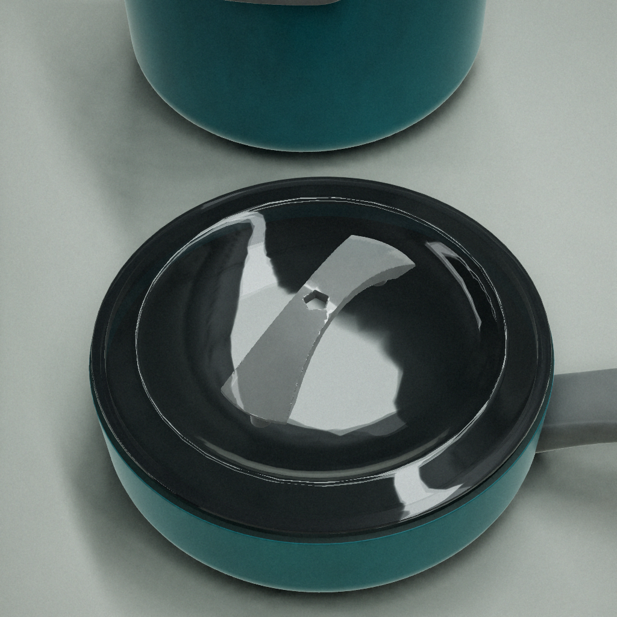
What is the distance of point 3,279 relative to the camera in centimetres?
53.7

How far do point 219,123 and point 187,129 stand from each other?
21 mm

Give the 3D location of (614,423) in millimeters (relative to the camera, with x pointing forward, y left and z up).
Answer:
(464, -73, -27)

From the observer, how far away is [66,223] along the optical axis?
1.806 ft

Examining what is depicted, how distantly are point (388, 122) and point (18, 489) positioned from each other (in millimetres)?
151

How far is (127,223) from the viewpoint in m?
0.550

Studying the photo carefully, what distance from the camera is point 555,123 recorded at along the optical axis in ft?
1.878

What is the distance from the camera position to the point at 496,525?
18.94 inches

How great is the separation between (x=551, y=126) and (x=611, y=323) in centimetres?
7.6

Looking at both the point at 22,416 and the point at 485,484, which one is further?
the point at 22,416

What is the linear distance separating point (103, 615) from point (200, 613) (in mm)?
23

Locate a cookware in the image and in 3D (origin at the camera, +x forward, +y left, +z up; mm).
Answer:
[382, 414], at (465, -18, -25)

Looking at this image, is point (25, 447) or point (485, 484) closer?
point (485, 484)

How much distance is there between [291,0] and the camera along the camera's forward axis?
1.595ft

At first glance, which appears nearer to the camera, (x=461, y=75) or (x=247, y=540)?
(x=247, y=540)

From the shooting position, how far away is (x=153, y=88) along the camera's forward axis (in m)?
0.572

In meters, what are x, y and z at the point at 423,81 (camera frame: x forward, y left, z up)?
(0.550, -0.032, 0.064)

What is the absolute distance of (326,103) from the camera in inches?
21.32
